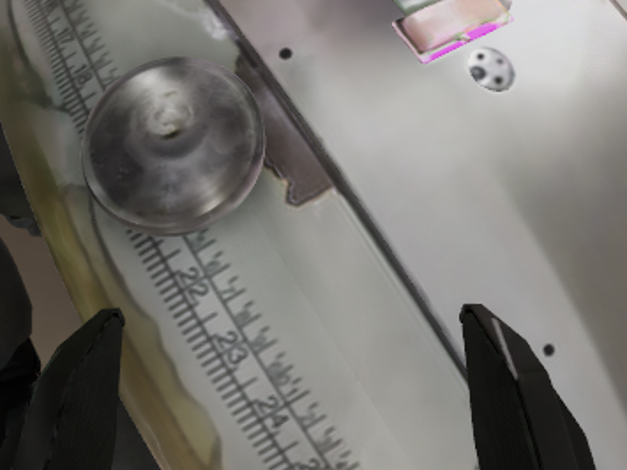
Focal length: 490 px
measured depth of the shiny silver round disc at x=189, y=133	15.6 cm.
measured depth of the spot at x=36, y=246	95.4 cm.
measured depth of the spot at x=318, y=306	16.1 cm.
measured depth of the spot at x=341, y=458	15.0 cm.
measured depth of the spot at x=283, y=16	18.6 cm.
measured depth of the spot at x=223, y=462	14.9 cm.
